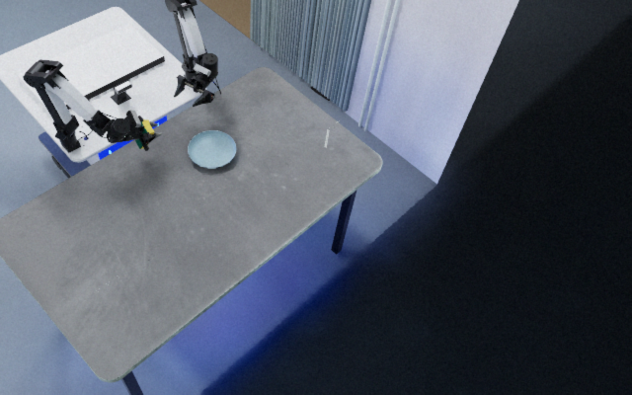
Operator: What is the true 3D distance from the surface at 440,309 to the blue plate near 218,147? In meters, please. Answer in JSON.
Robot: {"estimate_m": 1.38}
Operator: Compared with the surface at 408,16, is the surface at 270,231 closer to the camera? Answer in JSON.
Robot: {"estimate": true}
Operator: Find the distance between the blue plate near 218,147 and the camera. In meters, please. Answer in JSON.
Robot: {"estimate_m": 2.40}
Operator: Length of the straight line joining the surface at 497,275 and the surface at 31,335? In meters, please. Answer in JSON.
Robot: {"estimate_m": 2.29}
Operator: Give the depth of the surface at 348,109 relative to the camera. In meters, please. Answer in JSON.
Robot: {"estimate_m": 3.58}
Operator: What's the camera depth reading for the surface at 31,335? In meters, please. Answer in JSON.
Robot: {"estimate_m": 2.63}
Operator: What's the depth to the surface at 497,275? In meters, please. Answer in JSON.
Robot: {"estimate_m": 3.05}
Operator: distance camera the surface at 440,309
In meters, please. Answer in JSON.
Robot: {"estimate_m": 2.90}
